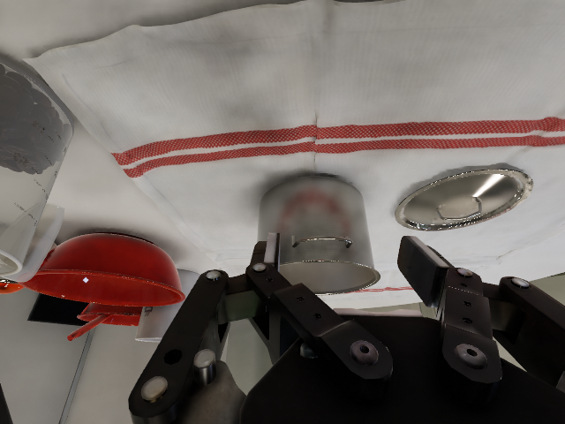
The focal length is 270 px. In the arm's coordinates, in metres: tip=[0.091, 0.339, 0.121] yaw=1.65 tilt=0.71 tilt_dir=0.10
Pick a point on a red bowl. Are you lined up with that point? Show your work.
Red bowl: pixel (96, 259)
Spot straight below the gripper: (329, 169)
Gap right in the picture ≈ -0.206 m
Gap up in the picture ≈ -0.088 m
Picture right, in the arm's axes = (cos(yaw), sin(yaw)) = (cos(1.65), sin(1.65)) = (-0.079, 0.997)
Picture up, in the arm's axes = (-sin(yaw), cos(yaw)) = (-0.997, -0.079)
Move = gap right × picture right + gap up × picture up = -0.206 × (-0.079, 0.997) + (-0.088) × (-0.997, -0.079) = (0.104, -0.198) m
New position = tip + move = (0.091, 0.339) + (0.104, -0.198) = (0.195, 0.141) m
Distance to move = √(0.104² + (-0.198)²) = 0.224 m
Lined up (within 0.02 m)? 0.224 ≥ 0.02, so no
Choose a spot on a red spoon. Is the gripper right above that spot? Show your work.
Red spoon: pixel (87, 328)
Spot straight below the gripper: (329, 169)
Gap right in the picture ≈ -0.322 m
Gap up in the picture ≈ -0.284 m
Picture right, in the arm's axes = (cos(yaw), sin(yaw)) = (cos(1.65), sin(1.65)) = (-0.079, 0.997)
Picture up, in the arm's axes = (-sin(yaw), cos(yaw)) = (-0.997, -0.079)
Move = gap right × picture right + gap up × picture up = -0.322 × (-0.079, 0.997) + (-0.284) × (-0.997, -0.079) = (0.309, -0.299) m
New position = tip + move = (0.091, 0.339) + (0.309, -0.299) = (0.400, 0.040) m
Distance to move = √(0.309² + (-0.299)²) = 0.430 m
Lined up (within 0.02 m)? 0.430 ≥ 0.02, so no
